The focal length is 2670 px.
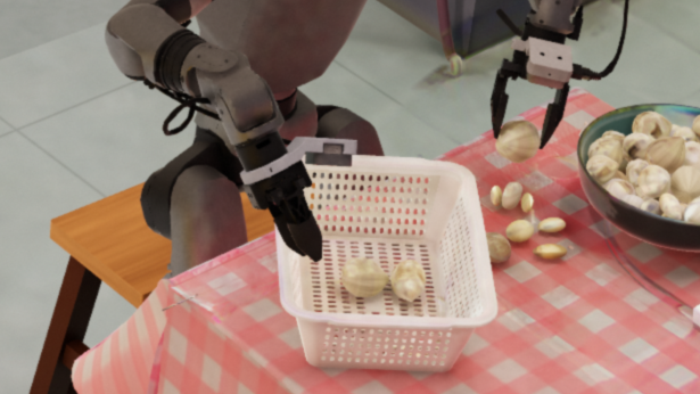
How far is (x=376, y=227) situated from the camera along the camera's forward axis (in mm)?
3085

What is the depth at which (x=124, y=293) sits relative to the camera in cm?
349.3

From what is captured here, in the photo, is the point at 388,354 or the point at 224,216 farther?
the point at 224,216

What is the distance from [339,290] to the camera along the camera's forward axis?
2.999m

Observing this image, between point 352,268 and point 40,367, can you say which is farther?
point 40,367

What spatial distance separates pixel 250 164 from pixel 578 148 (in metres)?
0.537

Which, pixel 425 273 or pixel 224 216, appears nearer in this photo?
pixel 425 273

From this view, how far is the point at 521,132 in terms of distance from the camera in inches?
118.78

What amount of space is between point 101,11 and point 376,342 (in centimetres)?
209.7

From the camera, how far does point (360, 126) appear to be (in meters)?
3.386

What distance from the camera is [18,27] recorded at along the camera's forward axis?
4.772 m

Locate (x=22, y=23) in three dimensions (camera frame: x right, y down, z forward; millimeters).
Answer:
(-588, -311, 4785)

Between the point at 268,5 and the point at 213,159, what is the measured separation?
27.9 centimetres

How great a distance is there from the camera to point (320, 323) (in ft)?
9.300

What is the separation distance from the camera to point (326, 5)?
10.243 ft

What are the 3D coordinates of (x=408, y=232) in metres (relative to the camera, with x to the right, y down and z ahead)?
(0.067, 0.041, 3.091)

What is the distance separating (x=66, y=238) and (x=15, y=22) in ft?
4.272
